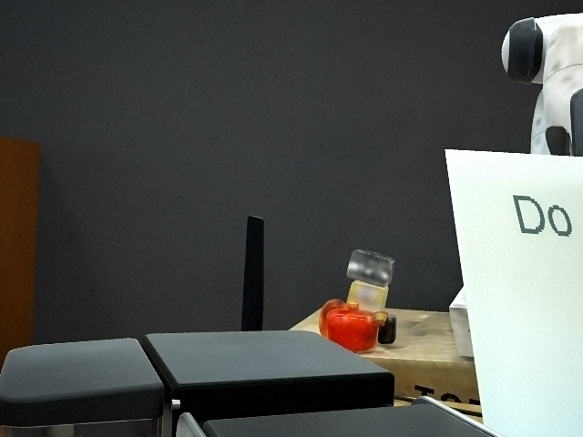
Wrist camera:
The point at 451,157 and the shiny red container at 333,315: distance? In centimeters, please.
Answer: 107.7 centimeters.
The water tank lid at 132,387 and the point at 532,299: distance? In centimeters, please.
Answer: 30.7 centimeters.
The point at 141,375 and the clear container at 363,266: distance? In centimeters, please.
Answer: 138.5 centimeters.
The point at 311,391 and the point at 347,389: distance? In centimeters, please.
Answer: 2.0 centimeters.
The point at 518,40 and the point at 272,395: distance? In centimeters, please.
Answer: 87.8 centimeters.
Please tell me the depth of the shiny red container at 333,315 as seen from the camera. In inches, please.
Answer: 62.5 inches.
